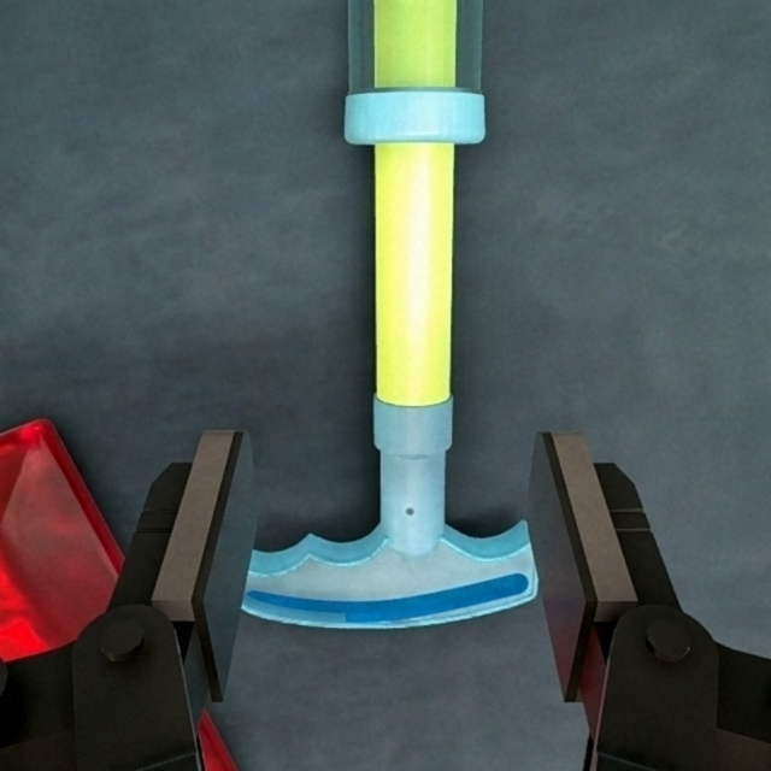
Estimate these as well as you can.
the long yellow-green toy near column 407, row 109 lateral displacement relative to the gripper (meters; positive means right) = 0.003
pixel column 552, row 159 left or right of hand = right
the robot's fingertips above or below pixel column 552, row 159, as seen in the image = below
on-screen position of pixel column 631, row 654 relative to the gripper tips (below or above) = below
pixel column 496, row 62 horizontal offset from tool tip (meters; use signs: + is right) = 0.025
